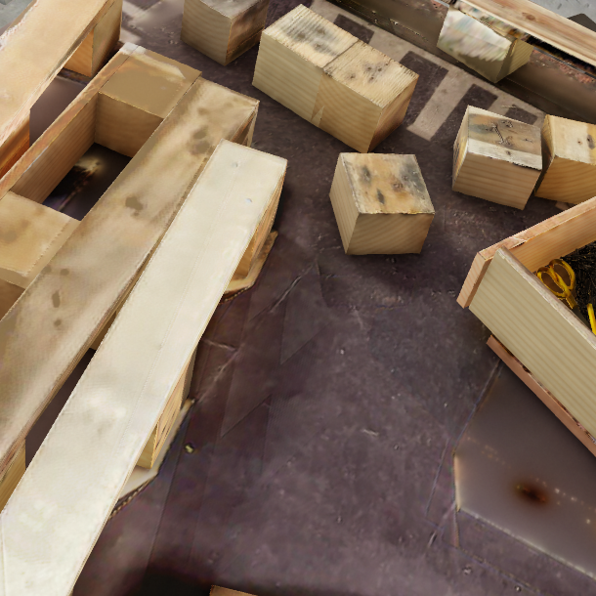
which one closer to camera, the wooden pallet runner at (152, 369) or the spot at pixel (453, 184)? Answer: The wooden pallet runner at (152, 369).
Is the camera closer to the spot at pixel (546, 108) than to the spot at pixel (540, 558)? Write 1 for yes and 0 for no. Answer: 0
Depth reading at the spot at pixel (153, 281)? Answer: 103.8 cm.
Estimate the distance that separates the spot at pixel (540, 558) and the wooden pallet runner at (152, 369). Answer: 39.9 cm.
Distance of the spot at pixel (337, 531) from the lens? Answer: 101.2 cm.
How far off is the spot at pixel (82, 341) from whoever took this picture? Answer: 98.8 cm.
